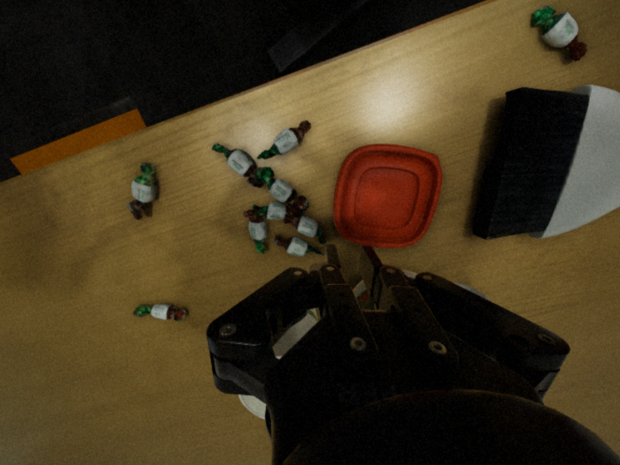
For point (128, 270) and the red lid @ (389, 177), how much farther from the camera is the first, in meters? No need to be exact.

0.05 m.

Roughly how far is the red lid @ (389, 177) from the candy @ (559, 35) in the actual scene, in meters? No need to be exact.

0.18 m

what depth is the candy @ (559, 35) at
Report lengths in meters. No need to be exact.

Roughly 0.19 m from the viewpoint.

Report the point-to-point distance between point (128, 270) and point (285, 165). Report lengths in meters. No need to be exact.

Looks like 0.25 m.

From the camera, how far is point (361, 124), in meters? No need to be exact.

It's about 0.23 m away.

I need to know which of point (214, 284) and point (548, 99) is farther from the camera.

Point (214, 284) lies farther out.

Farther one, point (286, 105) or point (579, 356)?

Farther: point (579, 356)

